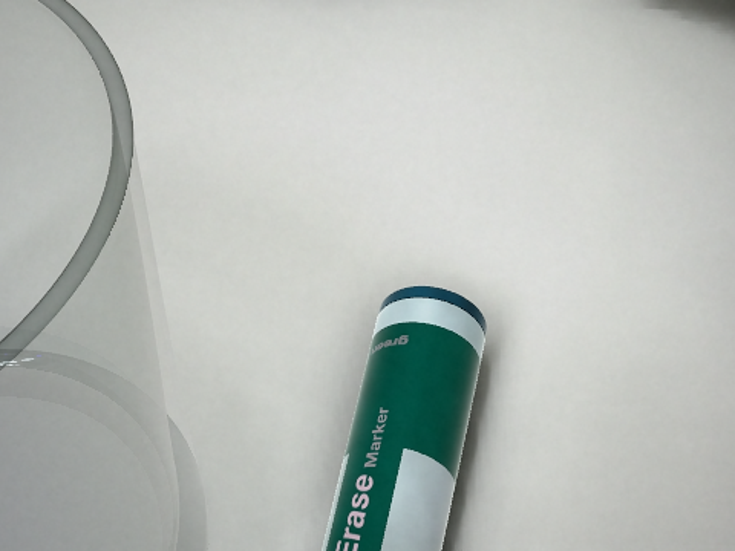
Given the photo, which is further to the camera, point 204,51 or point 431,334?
point 204,51

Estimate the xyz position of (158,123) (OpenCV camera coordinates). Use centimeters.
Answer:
(-4.5, -3.3, 25.3)

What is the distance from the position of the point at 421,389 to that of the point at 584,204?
0.071 meters

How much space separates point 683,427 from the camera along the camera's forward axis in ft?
0.664

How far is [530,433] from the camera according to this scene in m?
0.202

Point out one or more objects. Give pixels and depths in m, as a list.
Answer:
- dry erase marker [424, 349]: 0.190 m

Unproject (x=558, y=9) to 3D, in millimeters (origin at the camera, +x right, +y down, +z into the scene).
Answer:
(46, -64, 277)

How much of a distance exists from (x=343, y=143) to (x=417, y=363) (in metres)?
0.075

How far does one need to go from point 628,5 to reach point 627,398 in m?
0.114

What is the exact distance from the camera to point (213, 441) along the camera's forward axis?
0.201 meters

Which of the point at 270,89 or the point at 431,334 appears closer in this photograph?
the point at 431,334

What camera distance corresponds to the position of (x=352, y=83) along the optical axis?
0.855 ft

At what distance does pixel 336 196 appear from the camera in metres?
0.238

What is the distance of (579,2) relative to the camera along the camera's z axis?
0.279 m

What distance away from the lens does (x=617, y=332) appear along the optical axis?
21.6 centimetres

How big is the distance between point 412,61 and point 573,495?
11.4 centimetres

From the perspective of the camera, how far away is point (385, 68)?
26.4 centimetres
